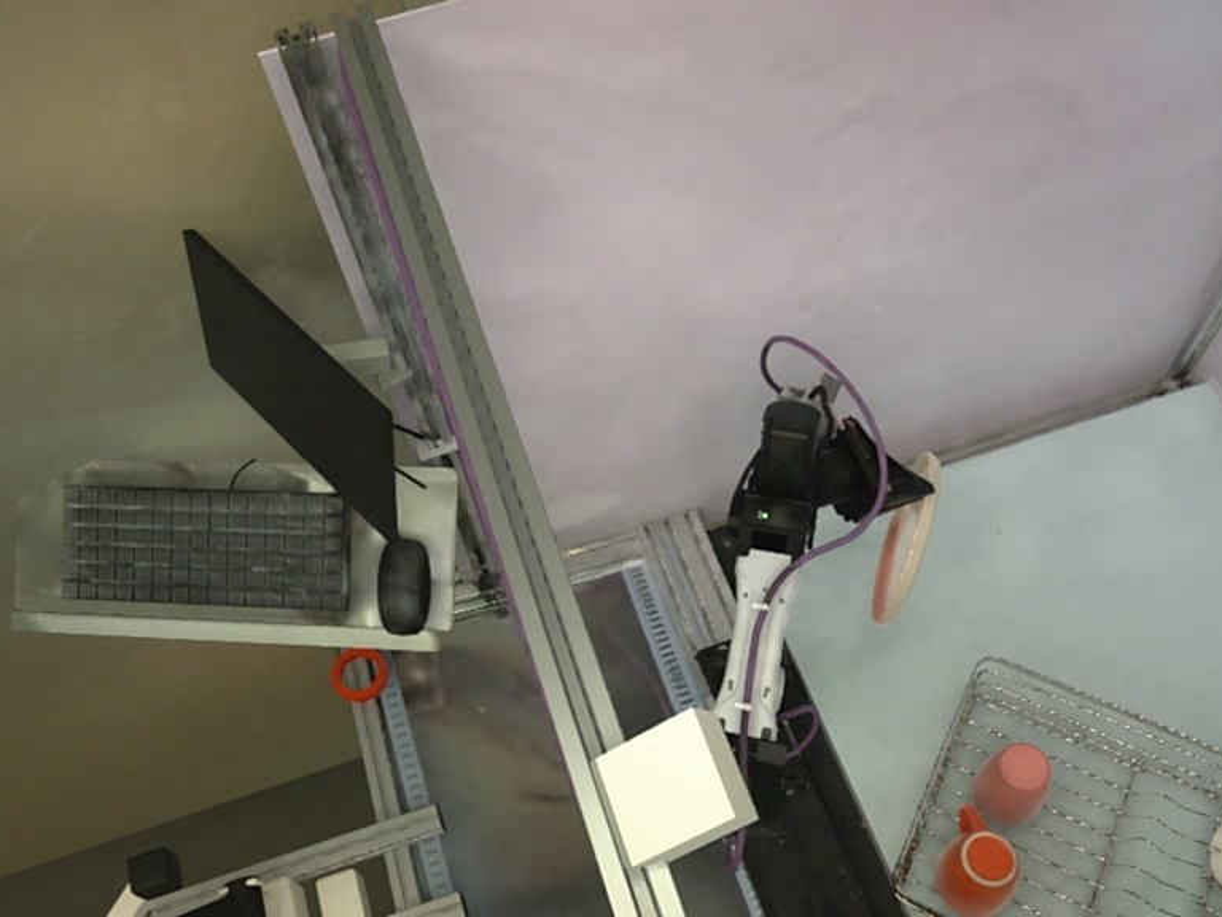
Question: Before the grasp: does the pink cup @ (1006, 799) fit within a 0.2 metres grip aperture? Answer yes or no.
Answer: yes

